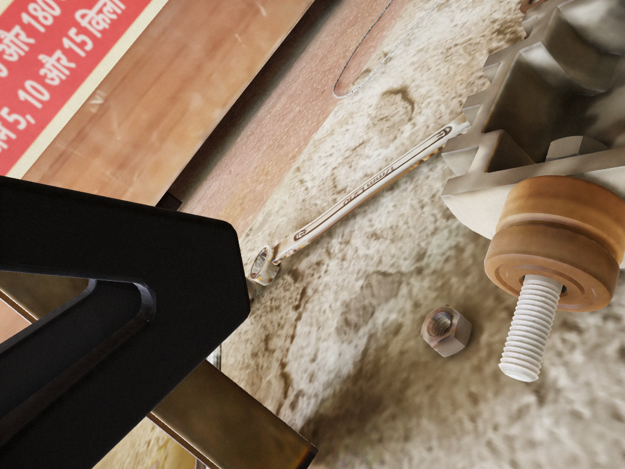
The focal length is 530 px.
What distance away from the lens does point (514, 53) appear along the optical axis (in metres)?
0.205

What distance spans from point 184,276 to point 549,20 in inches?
7.46

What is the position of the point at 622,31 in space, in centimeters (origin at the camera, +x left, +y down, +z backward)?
(-11.7, -7.6, -19.9)

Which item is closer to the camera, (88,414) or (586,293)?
(88,414)

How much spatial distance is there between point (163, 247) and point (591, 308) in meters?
0.123

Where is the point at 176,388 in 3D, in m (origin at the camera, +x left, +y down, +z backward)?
(0.048, 0.054, -0.185)

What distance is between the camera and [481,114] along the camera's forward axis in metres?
0.196

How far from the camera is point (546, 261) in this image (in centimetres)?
13.2

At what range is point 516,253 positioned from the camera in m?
0.137

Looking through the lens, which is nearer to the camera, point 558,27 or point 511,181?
point 511,181

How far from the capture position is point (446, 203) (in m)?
0.184

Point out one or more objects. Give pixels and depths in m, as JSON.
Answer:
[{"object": "silver combination wrench", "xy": [323, 223], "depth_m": 0.329}, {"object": "brown round spacer", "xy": [552, 232], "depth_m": 0.134}, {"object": "brownish hex nut", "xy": [428, 331], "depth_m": 0.206}, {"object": "threaded bolt", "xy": [522, 363], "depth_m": 0.132}]

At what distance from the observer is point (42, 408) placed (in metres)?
0.058

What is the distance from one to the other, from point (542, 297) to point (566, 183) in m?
0.031

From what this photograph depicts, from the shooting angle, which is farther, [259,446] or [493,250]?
[259,446]

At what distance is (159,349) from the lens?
0.067 metres

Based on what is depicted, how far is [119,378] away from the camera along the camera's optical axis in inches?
2.50
